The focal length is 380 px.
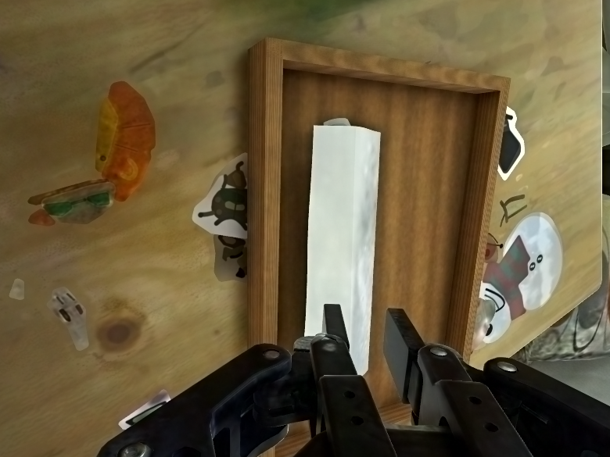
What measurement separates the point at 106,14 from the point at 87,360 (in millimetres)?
155

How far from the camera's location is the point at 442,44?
0.24 meters

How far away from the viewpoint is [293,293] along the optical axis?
21.6 centimetres

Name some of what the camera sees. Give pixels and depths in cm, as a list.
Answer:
- wooden tray wall (468, 283): 26.3 cm

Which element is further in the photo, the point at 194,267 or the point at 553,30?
the point at 553,30

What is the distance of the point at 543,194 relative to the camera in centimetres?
31.7

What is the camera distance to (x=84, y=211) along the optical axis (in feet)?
0.55

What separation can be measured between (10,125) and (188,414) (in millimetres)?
139

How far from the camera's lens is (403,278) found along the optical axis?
25.3 centimetres

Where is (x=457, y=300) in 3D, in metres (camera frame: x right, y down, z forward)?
(0.108, 0.051, 0.273)

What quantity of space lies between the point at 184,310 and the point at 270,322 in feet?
0.15

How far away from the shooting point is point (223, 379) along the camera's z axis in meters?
0.10

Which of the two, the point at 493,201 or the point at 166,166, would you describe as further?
the point at 493,201

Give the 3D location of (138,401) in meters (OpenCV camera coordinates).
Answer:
(-0.087, 0.090, 0.194)

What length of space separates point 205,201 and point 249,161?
0.099 feet

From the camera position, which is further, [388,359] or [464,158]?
[464,158]

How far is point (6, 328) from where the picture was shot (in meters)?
0.16

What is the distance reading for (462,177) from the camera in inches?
10.21
